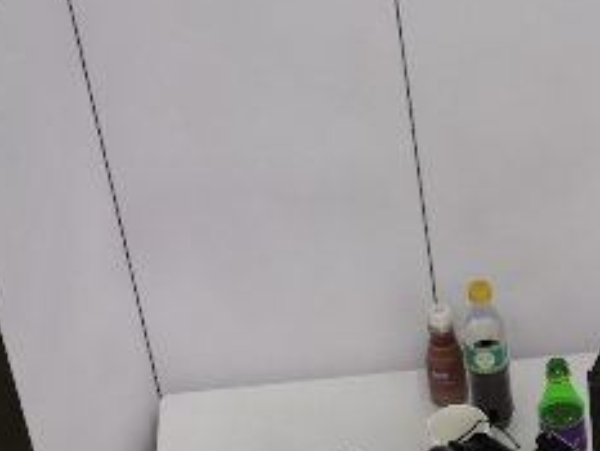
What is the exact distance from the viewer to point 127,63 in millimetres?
3210

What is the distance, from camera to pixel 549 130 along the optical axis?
3.270 m

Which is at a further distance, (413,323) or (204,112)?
(413,323)

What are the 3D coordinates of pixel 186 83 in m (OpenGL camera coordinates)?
(-0.147, 0.183, -3.230)

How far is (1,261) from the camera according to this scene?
2.981 m

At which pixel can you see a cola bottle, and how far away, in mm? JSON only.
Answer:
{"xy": [490, 382], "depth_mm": 3336}

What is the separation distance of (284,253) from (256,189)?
118mm

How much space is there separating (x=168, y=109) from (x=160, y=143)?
5.6 cm

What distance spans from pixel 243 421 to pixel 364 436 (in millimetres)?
179

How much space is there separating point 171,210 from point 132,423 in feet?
1.060

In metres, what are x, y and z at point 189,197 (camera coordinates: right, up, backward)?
(-0.149, 0.038, -3.347)

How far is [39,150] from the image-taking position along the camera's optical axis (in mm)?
3084

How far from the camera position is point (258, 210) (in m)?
3.360

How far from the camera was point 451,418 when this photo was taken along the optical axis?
3335mm

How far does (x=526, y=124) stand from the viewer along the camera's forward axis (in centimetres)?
326.4

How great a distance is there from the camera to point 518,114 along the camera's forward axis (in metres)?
3.254
